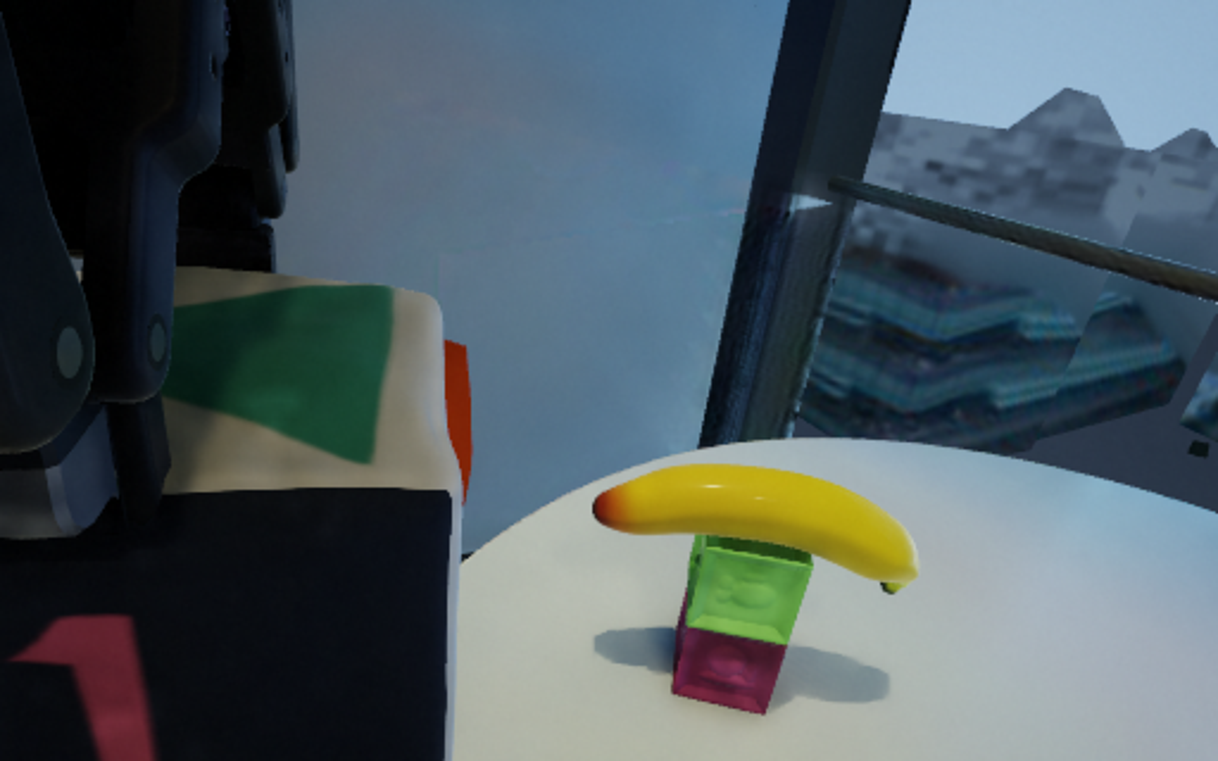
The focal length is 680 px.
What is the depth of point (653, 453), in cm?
168.1
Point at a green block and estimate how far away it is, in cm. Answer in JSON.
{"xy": [717, 571], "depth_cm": 34.9}
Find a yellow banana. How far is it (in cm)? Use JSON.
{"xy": [788, 521], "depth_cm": 32.8}
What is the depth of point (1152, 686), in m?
0.444
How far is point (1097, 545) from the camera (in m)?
0.591
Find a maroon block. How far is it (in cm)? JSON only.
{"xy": [714, 681], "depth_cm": 38.1}
